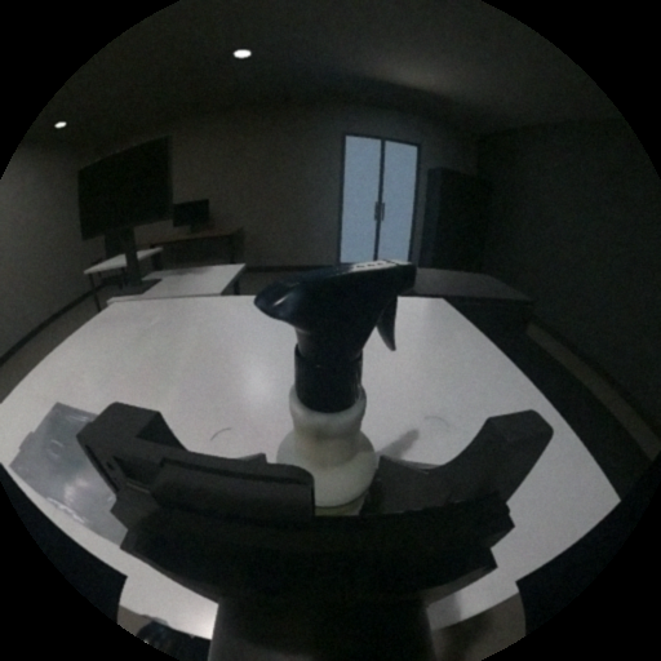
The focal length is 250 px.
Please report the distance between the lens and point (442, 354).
0.498 meters.

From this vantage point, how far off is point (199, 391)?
0.369 meters.

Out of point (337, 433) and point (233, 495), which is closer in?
Point (233, 495).

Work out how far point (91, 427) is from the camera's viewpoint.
0.037 meters.

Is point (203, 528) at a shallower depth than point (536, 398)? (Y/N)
Y.

